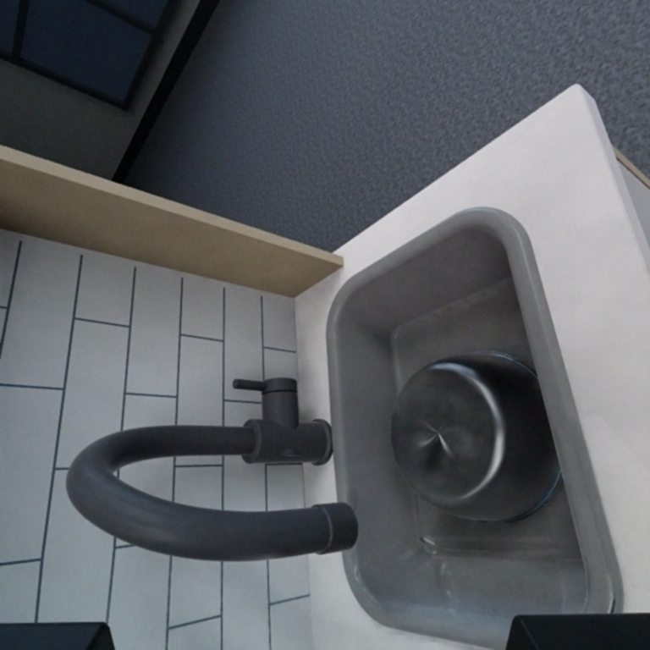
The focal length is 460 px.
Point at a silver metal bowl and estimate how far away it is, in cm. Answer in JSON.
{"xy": [480, 400], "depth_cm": 27.9}
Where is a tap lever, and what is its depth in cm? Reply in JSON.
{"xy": [249, 385], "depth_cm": 34.7}
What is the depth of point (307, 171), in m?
1.722
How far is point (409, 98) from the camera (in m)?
1.331
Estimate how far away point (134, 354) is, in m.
0.332
